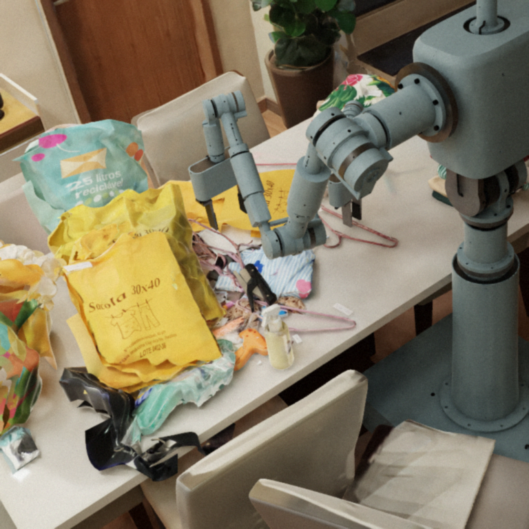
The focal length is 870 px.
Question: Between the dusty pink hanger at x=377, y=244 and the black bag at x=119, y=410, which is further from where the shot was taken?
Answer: The dusty pink hanger.

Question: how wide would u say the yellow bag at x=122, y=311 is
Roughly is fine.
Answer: 0.3 metres.

